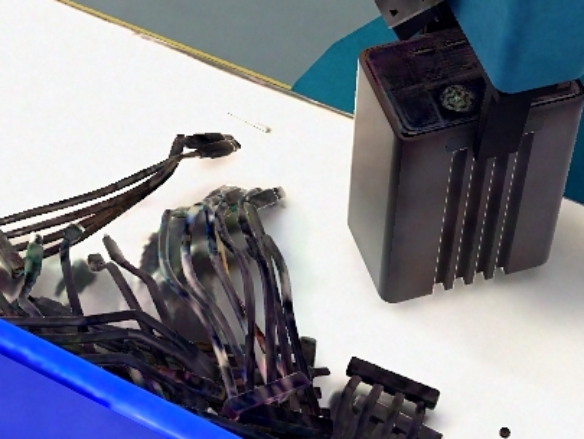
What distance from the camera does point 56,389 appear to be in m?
0.72

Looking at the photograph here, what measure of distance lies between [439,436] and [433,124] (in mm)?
171

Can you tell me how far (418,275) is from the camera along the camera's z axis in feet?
3.11

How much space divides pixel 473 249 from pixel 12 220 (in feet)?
0.90

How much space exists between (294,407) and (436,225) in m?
0.13

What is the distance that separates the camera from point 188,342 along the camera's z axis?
89.5 centimetres

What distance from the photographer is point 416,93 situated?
2.854ft

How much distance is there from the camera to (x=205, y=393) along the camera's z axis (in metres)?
0.88

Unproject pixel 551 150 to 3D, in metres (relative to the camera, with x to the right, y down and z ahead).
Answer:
(0.137, -0.036, 0.897)

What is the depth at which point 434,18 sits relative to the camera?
82.3 centimetres

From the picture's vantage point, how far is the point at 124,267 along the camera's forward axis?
3.087ft

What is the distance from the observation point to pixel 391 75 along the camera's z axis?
2.878 feet

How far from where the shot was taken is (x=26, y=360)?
2.380 ft

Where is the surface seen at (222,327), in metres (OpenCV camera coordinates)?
(-0.037, 0.058, 0.903)

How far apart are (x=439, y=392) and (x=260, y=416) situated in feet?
0.36

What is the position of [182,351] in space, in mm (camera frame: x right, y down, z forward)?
(-58, 70, 890)

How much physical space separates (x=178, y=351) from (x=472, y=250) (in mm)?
179

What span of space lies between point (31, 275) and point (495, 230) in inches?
10.29
